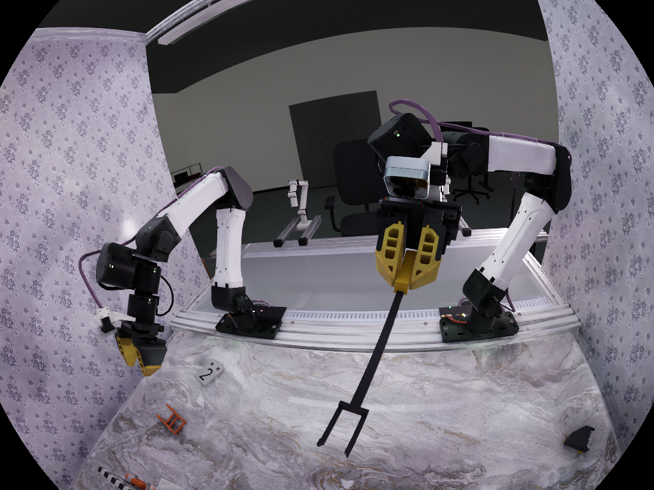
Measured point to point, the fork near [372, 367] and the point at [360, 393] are 2 cm apart.
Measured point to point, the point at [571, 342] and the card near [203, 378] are 90 cm apart.
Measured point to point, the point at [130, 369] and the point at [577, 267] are 129 cm apart.
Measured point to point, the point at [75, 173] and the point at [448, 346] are 102 cm apart.
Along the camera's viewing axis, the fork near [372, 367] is 16 cm out.
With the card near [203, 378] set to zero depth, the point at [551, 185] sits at -17 cm.
